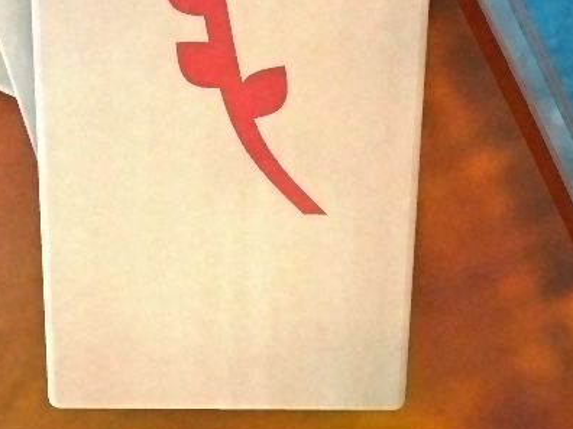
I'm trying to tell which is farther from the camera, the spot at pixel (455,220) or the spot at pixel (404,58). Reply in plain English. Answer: Between the spot at pixel (455,220) and the spot at pixel (404,58), the one lying at greater depth is the spot at pixel (455,220).
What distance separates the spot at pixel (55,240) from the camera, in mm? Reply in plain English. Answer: In this image, the depth of the spot at pixel (55,240) is roughly 125 millimetres.
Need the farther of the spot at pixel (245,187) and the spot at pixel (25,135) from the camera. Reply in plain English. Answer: Seen from the camera, of the spot at pixel (245,187) and the spot at pixel (25,135) the further one is the spot at pixel (25,135).
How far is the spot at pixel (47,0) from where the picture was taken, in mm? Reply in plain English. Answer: The camera's distance to the spot at pixel (47,0) comes out to 117 millimetres.
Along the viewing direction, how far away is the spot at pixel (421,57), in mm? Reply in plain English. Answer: Looking through the camera, the spot at pixel (421,57) is about 120 millimetres away.
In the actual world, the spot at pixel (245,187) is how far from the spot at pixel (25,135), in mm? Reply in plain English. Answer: A string stretched from the spot at pixel (245,187) to the spot at pixel (25,135) would measure 52 millimetres.
